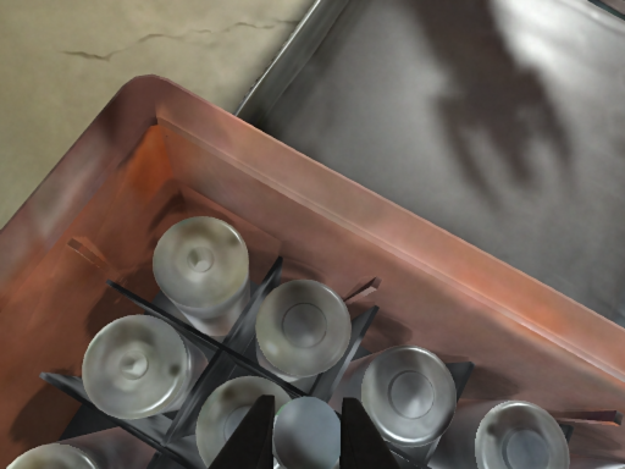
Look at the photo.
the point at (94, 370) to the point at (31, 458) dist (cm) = 3
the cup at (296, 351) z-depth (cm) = 17
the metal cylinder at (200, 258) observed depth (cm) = 19
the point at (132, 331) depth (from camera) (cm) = 17
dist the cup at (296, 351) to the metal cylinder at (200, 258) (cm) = 5
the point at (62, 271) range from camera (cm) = 16
